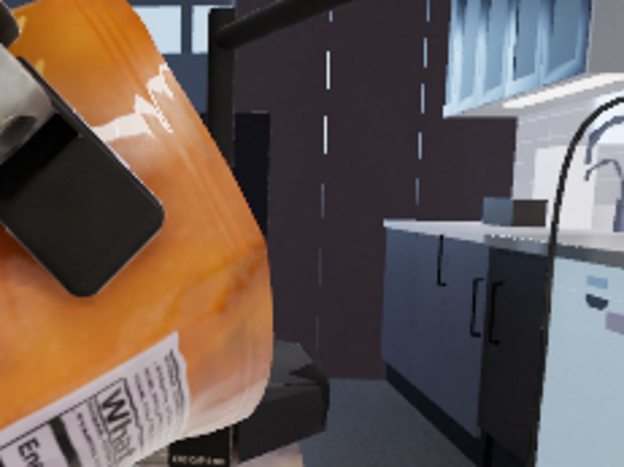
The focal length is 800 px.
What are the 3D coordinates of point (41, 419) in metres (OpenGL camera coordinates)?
(-0.046, -0.032, -0.126)

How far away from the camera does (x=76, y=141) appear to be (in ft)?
0.419

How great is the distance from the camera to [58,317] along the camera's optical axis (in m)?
0.129

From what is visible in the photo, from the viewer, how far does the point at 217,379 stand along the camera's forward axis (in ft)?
0.512

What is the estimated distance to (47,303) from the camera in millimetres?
130

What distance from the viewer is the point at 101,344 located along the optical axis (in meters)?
0.131

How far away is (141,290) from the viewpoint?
13.4 cm

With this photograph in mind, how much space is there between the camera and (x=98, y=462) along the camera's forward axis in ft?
0.468

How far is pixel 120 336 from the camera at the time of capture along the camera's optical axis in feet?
0.434

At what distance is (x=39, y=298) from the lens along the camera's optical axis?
5.10 inches
